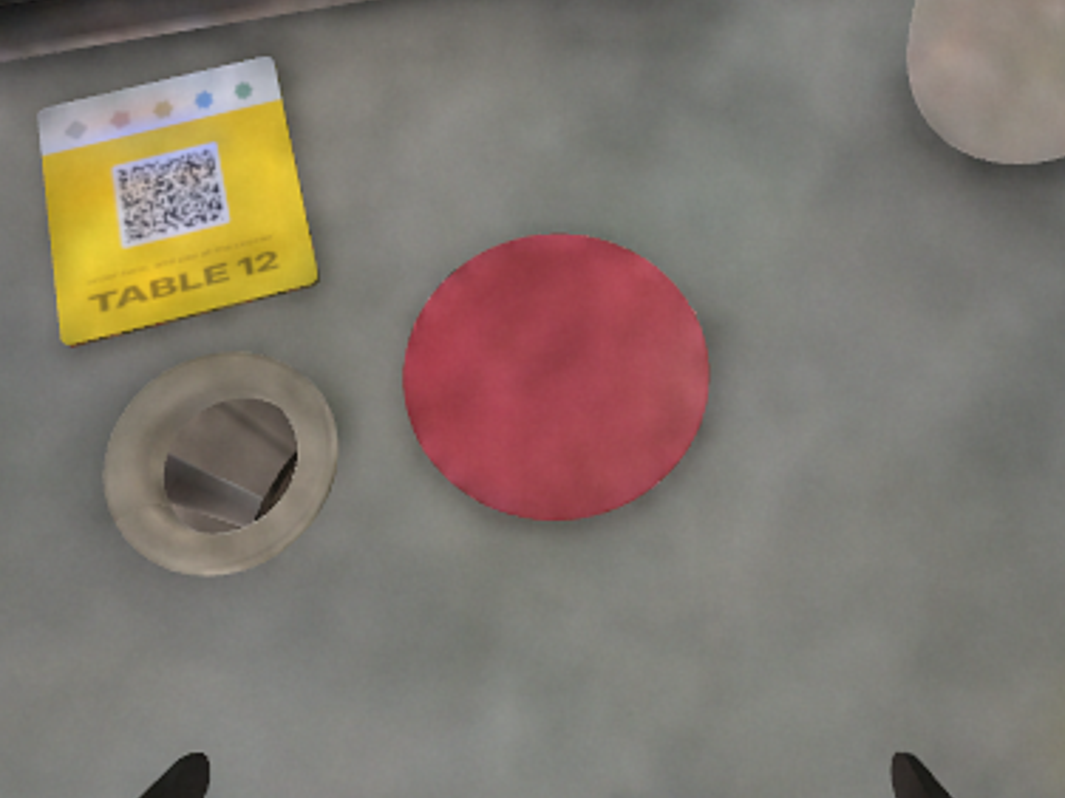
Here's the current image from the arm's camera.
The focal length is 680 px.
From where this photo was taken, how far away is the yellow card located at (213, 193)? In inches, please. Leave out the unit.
8.7
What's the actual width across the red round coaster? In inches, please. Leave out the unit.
3.6
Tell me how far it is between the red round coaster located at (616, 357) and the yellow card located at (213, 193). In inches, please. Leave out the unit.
5.6
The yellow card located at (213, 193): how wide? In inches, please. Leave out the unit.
3.2
